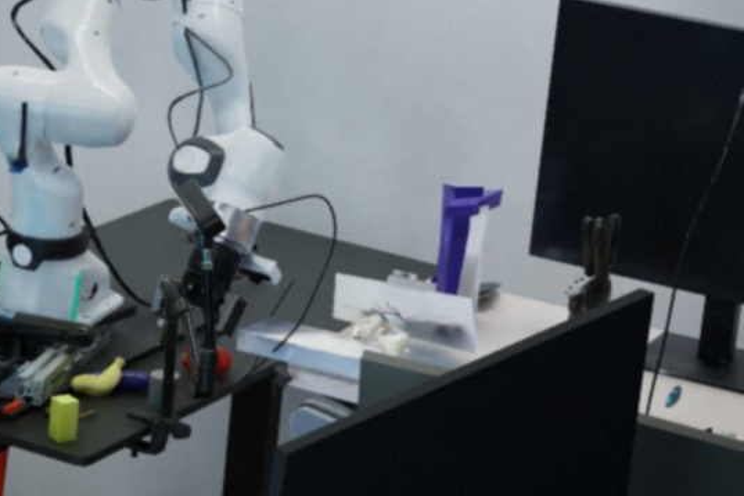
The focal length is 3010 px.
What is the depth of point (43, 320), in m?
4.585
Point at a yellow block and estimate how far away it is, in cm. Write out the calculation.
Pixel: (65, 421)
Opposite edges: (62, 441), (65, 394)
Apparent size = √((65 - 62)² + (441 - 394)²) = 47 px
Actual size ≈ 6.8 cm
Distance = focal length × actual size / apparent size = 3010 × 6.8 / 47 = 435.5 cm
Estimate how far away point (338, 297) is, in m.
4.504
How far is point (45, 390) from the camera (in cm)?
446.5
